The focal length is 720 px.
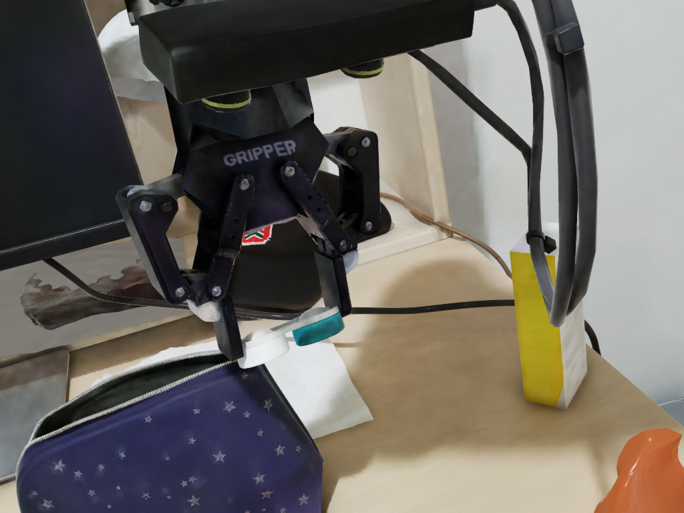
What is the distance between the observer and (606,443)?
0.505 m

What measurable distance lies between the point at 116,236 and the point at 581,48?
1.587ft

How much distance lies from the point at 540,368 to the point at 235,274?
365mm

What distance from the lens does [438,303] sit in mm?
726

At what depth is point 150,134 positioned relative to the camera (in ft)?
3.083

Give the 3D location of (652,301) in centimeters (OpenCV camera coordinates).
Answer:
(55.7, 8.1, 129.5)

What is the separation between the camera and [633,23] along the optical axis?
3.567ft

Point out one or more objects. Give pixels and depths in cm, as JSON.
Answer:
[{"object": "brown cord", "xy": [391, 197], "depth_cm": 95.8}, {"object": "black cable", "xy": [393, 312], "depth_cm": 64.8}]

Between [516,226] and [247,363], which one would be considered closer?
[247,363]

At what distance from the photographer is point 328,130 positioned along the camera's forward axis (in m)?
1.030

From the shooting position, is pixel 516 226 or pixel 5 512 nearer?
pixel 5 512

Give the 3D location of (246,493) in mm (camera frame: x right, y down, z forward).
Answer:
(-61, 152, 465)

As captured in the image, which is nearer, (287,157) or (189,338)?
(287,157)

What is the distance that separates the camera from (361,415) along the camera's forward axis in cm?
58.5

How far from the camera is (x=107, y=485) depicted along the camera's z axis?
449 mm

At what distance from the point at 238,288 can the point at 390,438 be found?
278mm

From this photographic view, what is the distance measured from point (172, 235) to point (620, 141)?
0.716 metres

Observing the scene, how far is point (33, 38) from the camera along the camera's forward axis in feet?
1.761
